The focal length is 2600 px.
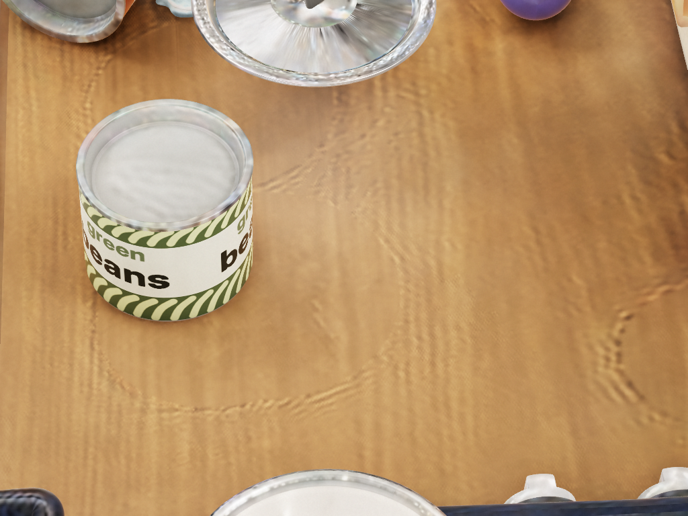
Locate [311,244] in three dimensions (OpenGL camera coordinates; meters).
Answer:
(-0.013, 0.006, -1.048)

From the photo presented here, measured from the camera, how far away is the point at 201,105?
3.339ft

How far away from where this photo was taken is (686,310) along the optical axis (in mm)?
1028

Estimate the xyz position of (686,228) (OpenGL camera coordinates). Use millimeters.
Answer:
(140, 12, -1057)

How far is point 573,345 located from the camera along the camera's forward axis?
101.5 cm

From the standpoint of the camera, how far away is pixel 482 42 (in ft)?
3.70

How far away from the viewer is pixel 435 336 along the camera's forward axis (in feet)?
3.34

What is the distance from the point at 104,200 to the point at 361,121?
14.4 centimetres

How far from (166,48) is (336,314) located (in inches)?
6.57

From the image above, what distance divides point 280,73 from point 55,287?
12.3cm

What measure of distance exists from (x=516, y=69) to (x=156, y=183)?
19.4 centimetres

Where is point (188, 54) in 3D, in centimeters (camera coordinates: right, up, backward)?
(-6.7, 8.8, -111.9)

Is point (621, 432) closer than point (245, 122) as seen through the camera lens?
Yes

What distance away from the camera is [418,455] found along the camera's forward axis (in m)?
0.98

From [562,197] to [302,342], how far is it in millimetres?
132

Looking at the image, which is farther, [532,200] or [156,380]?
[532,200]

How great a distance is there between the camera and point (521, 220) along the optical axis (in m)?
1.06

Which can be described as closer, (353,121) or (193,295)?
(193,295)

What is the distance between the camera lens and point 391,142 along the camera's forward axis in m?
1.09

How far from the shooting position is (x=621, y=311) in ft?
3.37

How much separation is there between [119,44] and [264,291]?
0.505ft
